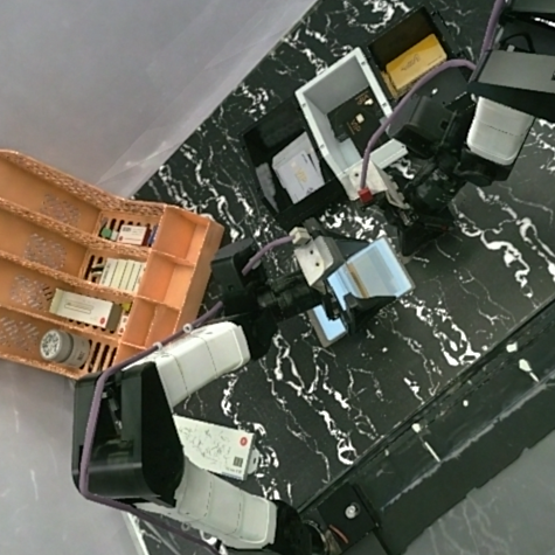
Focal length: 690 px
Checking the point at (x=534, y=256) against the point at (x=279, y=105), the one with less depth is the point at (x=534, y=256).
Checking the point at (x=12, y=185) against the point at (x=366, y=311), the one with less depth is the point at (x=366, y=311).
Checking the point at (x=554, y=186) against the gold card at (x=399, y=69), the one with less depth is the point at (x=554, y=186).
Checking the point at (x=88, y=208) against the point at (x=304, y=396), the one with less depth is the point at (x=304, y=396).
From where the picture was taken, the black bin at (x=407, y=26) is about 105.5 centimeters away.
